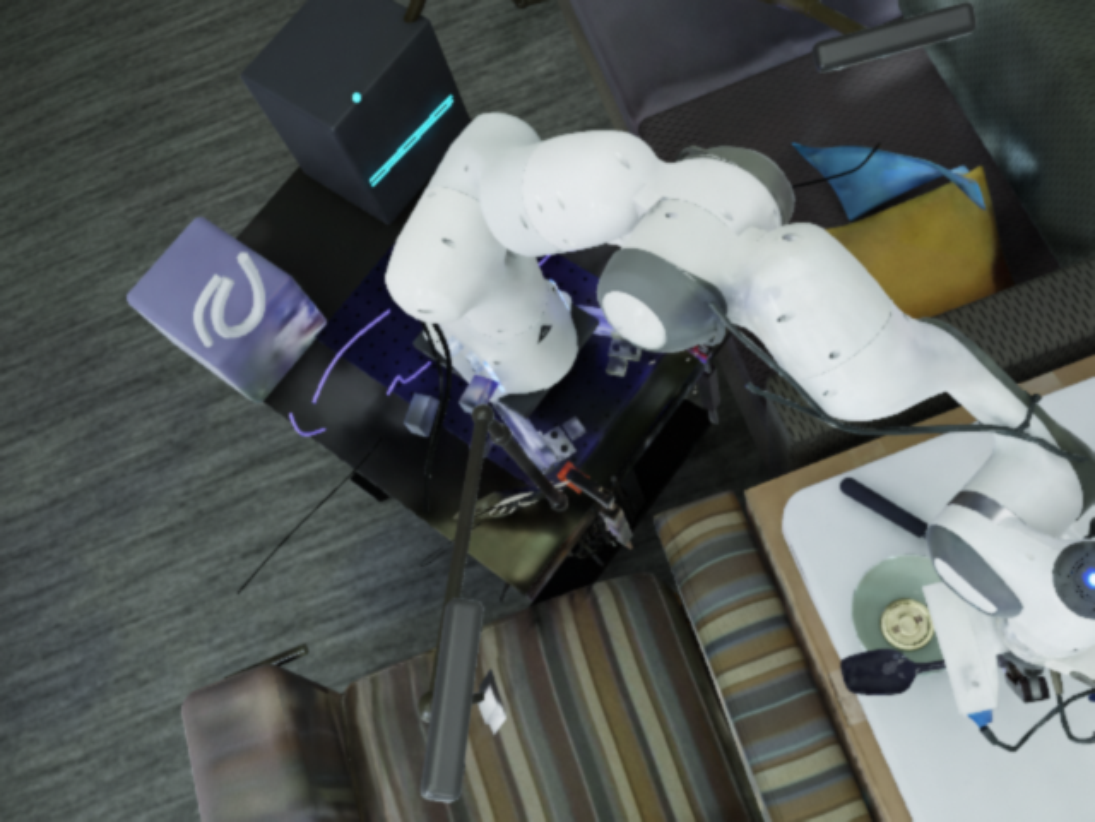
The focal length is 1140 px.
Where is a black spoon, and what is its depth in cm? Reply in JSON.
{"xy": [856, 673], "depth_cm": 131.2}
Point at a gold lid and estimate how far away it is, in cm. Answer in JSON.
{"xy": [897, 629], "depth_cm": 142.8}
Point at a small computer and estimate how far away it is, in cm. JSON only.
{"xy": [320, 72], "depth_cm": 156.3}
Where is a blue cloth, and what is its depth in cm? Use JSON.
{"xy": [863, 189], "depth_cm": 187.8}
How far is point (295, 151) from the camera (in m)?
1.734
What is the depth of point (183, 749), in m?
2.270
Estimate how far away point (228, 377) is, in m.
1.577
